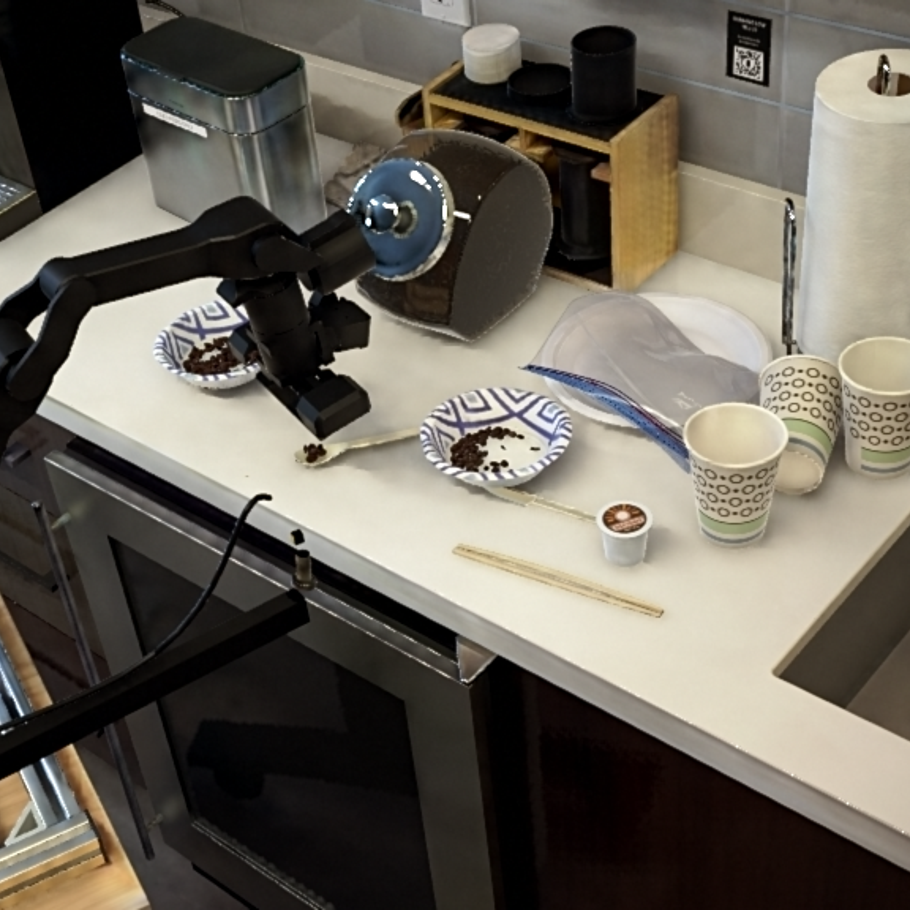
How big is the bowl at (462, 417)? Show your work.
Real size ≈ 14.9 cm
Opposite edges: (420, 437), (570, 437)
Apparent size = 570 - 420 = 150 px
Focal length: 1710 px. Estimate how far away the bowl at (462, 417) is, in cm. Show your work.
Distance from the camera = focal length · real size / apparent size = 1710 · 14.9 / 150 = 169.9 cm
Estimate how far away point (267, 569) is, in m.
1.733
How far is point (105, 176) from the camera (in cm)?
228.9
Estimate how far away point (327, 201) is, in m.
2.155
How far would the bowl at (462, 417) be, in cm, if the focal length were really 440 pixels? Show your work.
Distance from the camera = focal length · real size / apparent size = 440 · 14.9 / 150 = 43.7 cm
